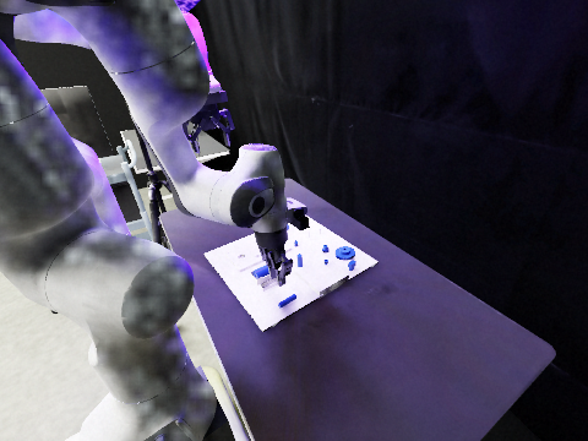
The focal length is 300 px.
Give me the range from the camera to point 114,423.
about 47.1 cm
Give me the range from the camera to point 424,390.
about 54.7 cm
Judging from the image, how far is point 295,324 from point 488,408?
about 41.0 cm
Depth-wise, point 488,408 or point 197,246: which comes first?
point 488,408
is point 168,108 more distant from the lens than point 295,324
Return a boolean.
false
